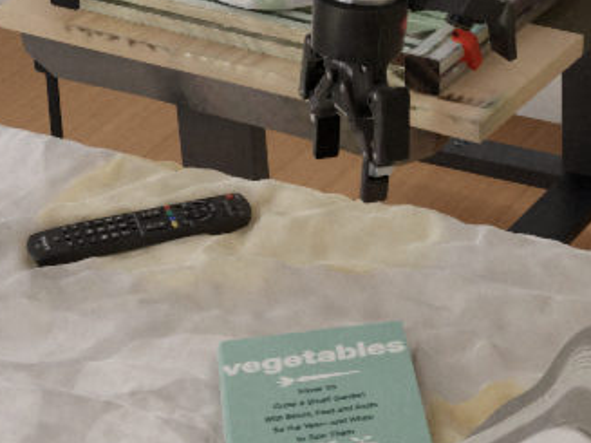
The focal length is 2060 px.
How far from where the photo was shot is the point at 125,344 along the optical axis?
5.971 ft

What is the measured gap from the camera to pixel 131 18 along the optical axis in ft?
7.620

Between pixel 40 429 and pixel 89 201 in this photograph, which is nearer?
pixel 40 429

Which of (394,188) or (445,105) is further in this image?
(394,188)

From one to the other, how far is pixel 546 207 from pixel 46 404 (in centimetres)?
159.1

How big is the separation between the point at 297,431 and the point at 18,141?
619mm

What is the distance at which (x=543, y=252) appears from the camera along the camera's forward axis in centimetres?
189.5

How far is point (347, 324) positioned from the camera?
182.2 centimetres

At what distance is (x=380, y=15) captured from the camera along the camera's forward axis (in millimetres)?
1595

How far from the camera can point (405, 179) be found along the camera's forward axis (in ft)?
11.561

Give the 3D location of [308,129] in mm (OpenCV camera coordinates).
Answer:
(14, -99, 2206)

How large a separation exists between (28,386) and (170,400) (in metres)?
0.127

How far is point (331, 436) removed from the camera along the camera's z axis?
1.647 meters

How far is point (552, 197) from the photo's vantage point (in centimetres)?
322.9

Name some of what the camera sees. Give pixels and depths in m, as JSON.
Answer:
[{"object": "teal book", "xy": [293, 393], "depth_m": 1.704}, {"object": "black tv remote control", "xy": [84, 243], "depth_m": 1.940}]

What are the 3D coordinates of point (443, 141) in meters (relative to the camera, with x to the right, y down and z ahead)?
(0.154, -0.083, 2.140)

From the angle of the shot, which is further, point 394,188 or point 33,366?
point 394,188

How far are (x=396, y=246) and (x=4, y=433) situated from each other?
16.88 inches
